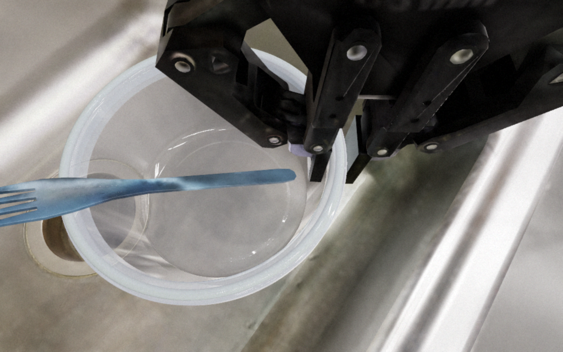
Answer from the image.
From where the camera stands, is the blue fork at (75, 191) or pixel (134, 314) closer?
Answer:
The blue fork at (75, 191)
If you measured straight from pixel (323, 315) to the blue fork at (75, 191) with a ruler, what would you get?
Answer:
189mm
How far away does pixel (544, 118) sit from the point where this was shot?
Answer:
169mm
